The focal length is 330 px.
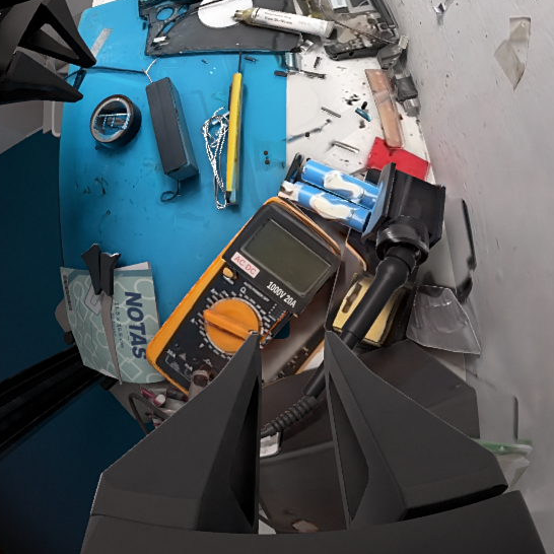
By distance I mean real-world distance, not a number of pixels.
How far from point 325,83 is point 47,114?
2.006 feet

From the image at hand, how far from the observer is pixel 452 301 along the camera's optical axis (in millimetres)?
250

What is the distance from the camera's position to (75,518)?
3.923 feet

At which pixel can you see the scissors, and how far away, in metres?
[101, 278], 0.283 metres

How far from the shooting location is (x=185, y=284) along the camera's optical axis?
298 millimetres

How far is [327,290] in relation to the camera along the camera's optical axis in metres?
0.30

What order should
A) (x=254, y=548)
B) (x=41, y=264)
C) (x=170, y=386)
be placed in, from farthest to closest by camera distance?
(x=41, y=264) → (x=170, y=386) → (x=254, y=548)

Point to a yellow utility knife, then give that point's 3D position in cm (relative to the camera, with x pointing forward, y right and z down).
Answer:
(230, 198), at (27.3, -4.0, -6.6)

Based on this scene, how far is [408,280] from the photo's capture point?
0.28 m

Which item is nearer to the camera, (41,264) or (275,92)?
(275,92)

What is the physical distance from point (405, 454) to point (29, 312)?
1.49 metres

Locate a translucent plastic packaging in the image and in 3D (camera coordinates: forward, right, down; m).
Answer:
[441,321], at (0.257, 0.141, 0.038)

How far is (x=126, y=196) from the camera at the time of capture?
293mm

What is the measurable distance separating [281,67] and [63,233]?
292 mm

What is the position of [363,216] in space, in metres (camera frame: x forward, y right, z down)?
(0.255, 0.069, -0.049)

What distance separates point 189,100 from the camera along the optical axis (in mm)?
284

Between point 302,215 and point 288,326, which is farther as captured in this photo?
point 288,326

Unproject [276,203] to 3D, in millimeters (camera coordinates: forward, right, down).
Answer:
(257, -1, -58)

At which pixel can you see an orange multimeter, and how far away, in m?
(192,354), 0.271 m

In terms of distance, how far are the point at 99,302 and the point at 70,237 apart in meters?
0.09

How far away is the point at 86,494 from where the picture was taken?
46.15 inches
